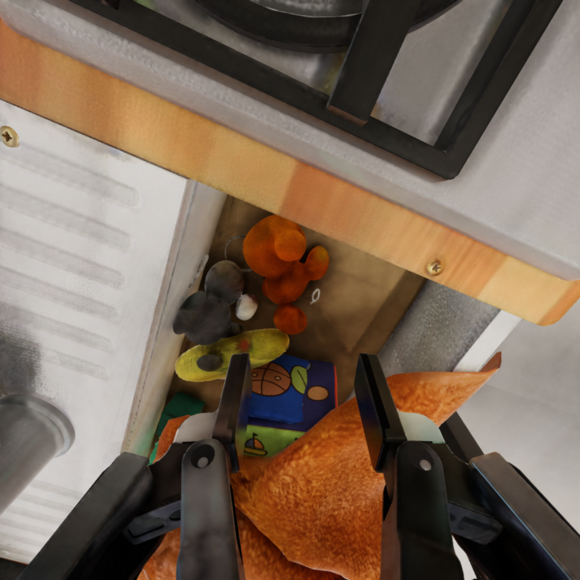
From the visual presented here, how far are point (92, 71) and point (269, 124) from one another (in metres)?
0.065

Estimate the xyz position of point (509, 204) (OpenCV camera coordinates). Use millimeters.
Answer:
(70, -28, 92)

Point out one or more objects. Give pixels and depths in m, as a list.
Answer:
- gray plush toy [204, 327]: 0.184 m
- orange plush toy [282, 271]: 0.181 m

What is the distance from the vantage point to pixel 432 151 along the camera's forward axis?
78 millimetres

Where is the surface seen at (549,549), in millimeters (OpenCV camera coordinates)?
(55, 55, 61)

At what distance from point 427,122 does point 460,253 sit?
0.053 m

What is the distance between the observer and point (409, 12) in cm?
6.0

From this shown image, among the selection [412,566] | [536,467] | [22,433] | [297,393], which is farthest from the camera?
[536,467]

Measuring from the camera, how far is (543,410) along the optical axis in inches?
33.86

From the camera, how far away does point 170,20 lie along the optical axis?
0.227ft

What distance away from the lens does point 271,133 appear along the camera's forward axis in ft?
0.299

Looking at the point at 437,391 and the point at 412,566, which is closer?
the point at 412,566

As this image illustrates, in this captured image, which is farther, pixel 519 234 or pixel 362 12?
pixel 519 234

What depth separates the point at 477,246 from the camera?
11.3 cm

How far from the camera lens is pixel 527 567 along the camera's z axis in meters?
0.070

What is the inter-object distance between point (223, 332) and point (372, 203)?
0.430 ft

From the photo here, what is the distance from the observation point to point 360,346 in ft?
0.765

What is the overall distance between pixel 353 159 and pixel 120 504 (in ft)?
0.367
